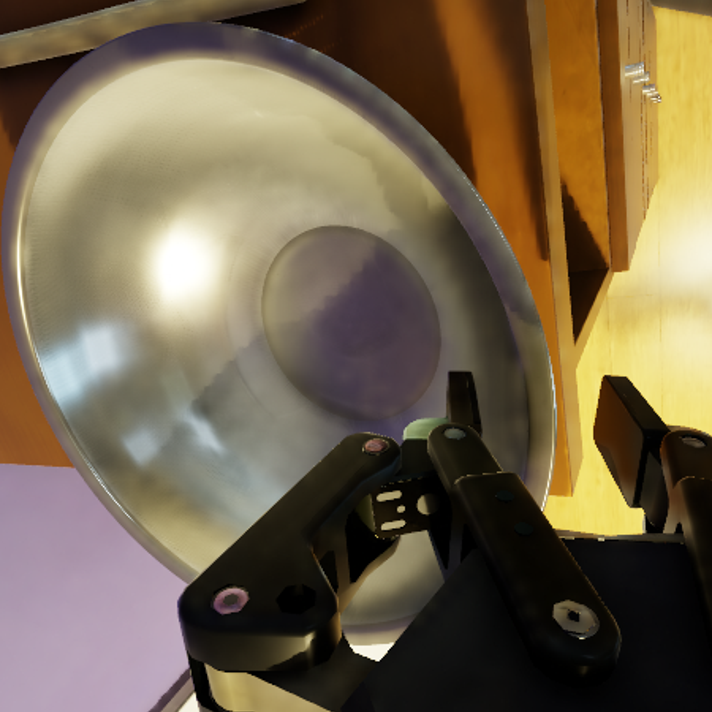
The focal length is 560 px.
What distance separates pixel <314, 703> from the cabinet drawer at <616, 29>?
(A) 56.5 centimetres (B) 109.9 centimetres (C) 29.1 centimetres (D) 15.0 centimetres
A
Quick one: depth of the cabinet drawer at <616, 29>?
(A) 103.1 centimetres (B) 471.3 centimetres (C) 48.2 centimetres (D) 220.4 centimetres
C
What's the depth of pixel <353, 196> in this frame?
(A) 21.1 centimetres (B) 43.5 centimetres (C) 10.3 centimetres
A
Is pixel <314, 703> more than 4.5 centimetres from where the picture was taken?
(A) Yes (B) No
A
